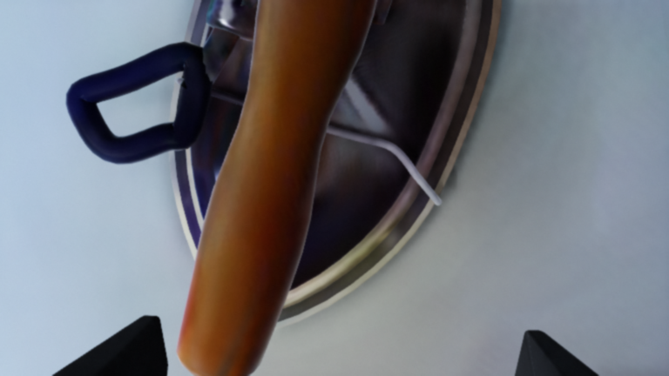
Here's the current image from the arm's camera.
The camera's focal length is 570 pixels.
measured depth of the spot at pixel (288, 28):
16 centimeters
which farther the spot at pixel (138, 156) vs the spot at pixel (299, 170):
the spot at pixel (138, 156)
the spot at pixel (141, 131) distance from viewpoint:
21 centimeters
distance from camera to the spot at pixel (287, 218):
17 centimeters
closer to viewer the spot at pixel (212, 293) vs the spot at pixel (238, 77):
the spot at pixel (212, 293)
